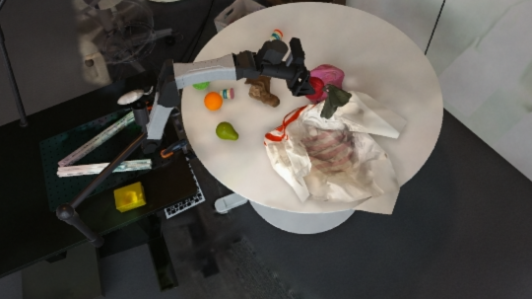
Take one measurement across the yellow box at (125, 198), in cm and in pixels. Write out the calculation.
Actual span ~ 9.9 cm
Opposite edges: (115, 202), (144, 192)
Span in pixels = sqrt((144 - 115)**2 + (202 - 192)**2) = 31 px
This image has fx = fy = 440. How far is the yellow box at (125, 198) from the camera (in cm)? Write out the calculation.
Depth = focal length * actual span / span in pixels = 440 * 9.9 / 31 = 140.5 cm
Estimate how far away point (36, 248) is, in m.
1.461
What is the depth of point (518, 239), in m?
2.131
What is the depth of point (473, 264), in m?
2.086
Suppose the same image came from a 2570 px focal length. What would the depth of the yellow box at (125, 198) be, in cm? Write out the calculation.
Depth = focal length * actual span / span in pixels = 2570 * 9.9 / 31 = 820.7 cm
